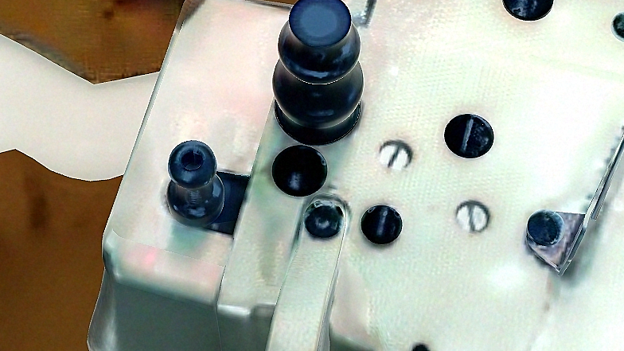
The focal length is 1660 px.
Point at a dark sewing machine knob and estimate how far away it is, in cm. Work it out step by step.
Location: (325, 68)
Opposite edges: (274, 69), (362, 69)
Size in pixels = 362 - 274 = 88 px
Physical size: about 1.9 cm
Depth = focal length * physical size / size in pixels = 1660 * 1.9 / 88 = 35.8 cm
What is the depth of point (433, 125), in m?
0.375
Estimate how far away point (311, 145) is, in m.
0.370
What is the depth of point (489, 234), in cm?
36.2
